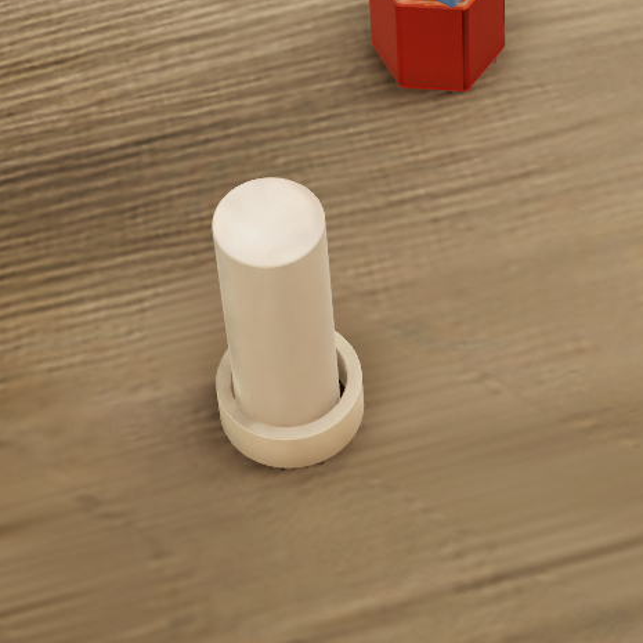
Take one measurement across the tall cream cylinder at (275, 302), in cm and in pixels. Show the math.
Actual size: about 2.9 cm
Opposite edges: (222, 308), (331, 296)
Size in the image = sqrt((331 - 222)^2 + (308 - 296)^2) = 110 px
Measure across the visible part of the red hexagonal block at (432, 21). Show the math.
Actual size: about 4.1 cm
Opposite edges: (370, 21), (504, 21)
Size in the image = 504 - 370 = 134 px
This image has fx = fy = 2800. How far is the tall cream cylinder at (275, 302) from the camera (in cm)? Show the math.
Depth = focal length * actual size / size in the image = 2800 * 2.9 / 110 = 73.8 cm
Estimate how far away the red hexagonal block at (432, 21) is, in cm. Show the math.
Depth = focal length * actual size / size in the image = 2800 * 4.1 / 134 = 85.7 cm
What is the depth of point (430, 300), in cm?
81.9
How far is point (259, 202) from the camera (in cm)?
73.2
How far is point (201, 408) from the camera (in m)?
0.799
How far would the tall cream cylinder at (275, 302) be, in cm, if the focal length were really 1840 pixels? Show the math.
Depth = focal length * actual size / size in the image = 1840 * 2.9 / 110 = 48.5 cm
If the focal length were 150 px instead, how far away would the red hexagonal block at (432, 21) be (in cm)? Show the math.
Depth = focal length * actual size / size in the image = 150 * 4.1 / 134 = 4.6 cm
